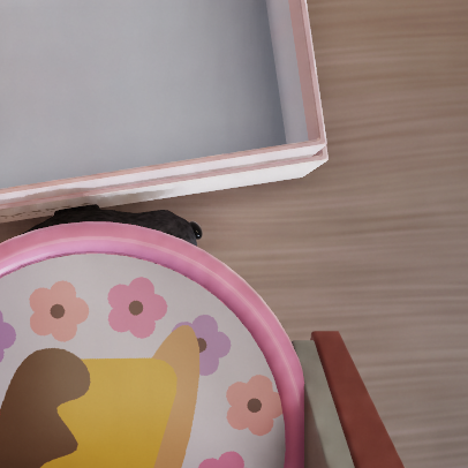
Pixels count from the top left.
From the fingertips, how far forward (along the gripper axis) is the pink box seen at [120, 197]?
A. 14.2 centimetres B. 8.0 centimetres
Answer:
A
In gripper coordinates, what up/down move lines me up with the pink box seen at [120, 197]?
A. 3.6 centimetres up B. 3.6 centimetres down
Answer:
B
